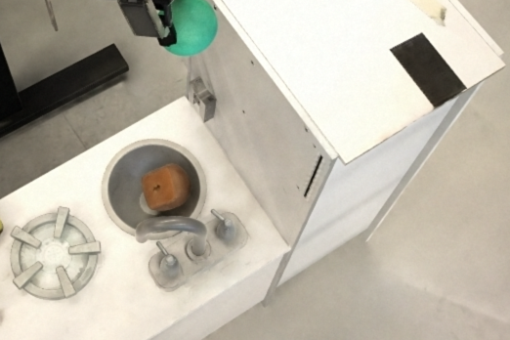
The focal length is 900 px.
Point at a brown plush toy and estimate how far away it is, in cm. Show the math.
Position in the image: (157, 192)
Edge pixels: (144, 196), (189, 179)
Apparent size = √((189 − 144)² + (196 − 179)²) = 48 px
Real size ≈ 7.7 cm
Distance from the camera = focal length × real size ÷ apparent size = 900 × 7.7 ÷ 48 = 144.4 cm
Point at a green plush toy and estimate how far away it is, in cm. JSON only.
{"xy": [201, 32], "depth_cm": 95.7}
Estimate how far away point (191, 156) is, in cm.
142.4
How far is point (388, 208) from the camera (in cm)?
162.3
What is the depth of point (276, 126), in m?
1.139
